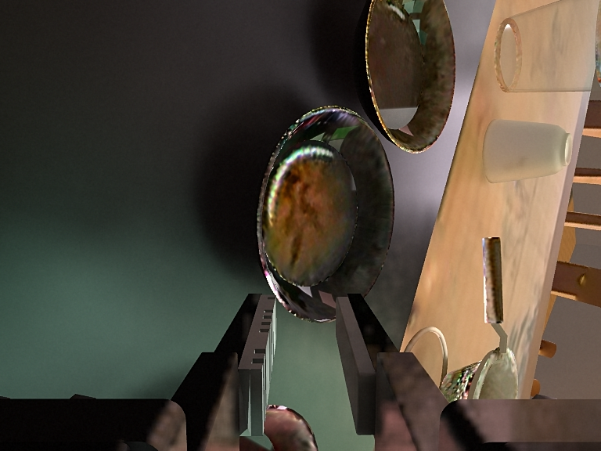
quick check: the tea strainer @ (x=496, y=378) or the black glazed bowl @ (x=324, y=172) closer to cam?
The black glazed bowl
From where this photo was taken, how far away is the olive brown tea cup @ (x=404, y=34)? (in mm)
218 millimeters
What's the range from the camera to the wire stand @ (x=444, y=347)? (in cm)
31.6 centimeters
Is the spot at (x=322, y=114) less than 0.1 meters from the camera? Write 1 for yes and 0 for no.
0
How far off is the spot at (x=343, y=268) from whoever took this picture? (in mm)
195 millimeters
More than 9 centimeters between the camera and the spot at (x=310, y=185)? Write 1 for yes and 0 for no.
1
